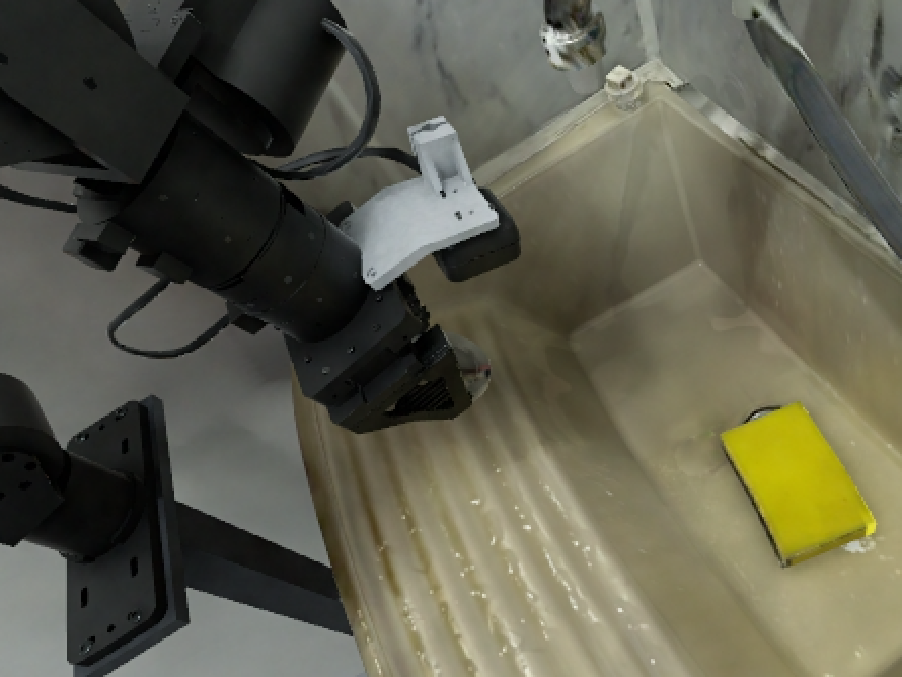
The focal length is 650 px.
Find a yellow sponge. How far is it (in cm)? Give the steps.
Location: (799, 517)
Opposite edges: (763, 415), (831, 549)
Size in the image = √((831 - 763)² + (549 - 415)²) = 150 px
True size ≈ 12.1 cm
Distance = focal length · true size / size in the image = 650 · 12.1 / 150 = 52.4 cm
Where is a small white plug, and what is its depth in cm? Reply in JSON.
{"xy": [617, 82], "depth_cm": 53.2}
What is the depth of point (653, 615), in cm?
42.8
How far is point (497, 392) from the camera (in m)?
0.542
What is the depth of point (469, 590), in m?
0.436
